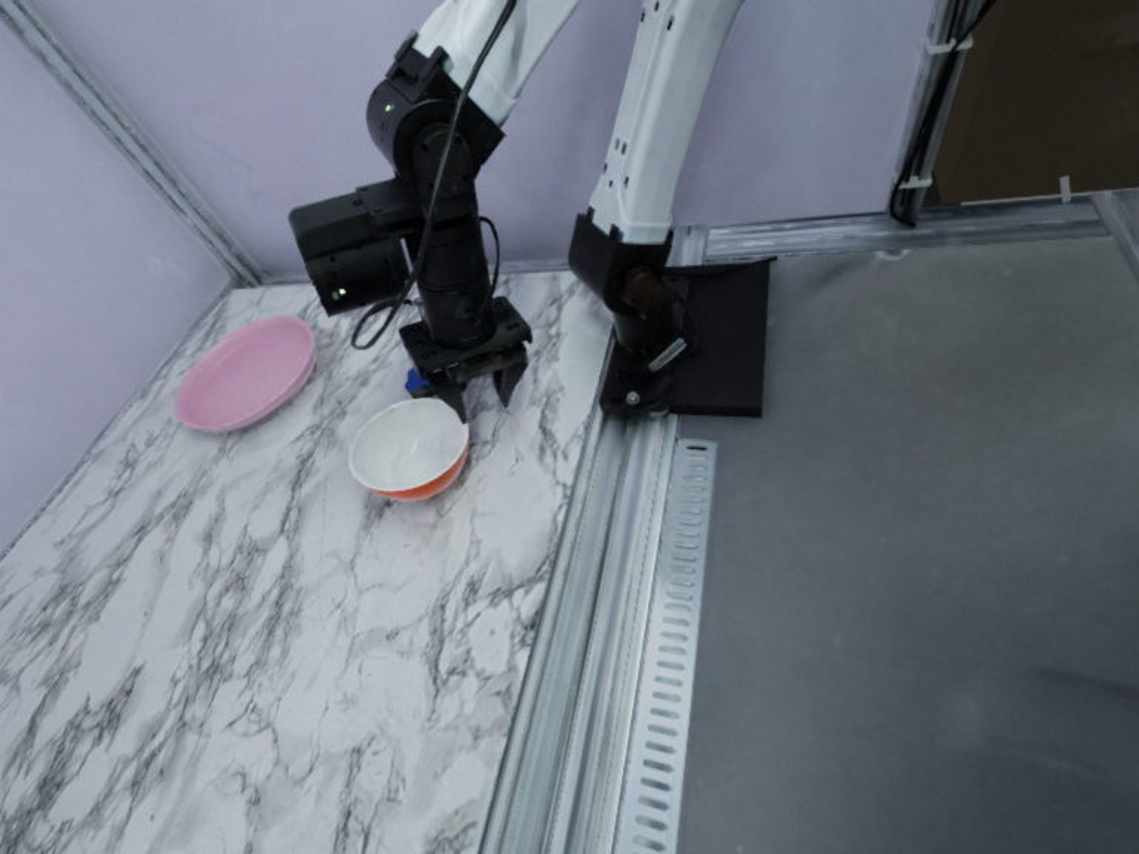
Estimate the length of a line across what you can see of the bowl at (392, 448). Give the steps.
Real size ≈ 11.9 cm
Edge pixels: (348, 449), (467, 449)
Size in pixels = 467 - 348 = 119 px
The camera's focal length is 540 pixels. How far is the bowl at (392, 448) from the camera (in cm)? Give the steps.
Distance from the camera = focal length · real size / size in pixels = 540 · 11.9 / 119 = 54.0 cm
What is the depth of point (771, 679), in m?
0.38
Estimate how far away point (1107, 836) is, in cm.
29.7
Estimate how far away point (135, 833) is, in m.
0.43
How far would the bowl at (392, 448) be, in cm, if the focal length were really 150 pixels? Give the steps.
Distance from the camera = focal length · real size / size in pixels = 150 · 11.9 / 119 = 15.0 cm
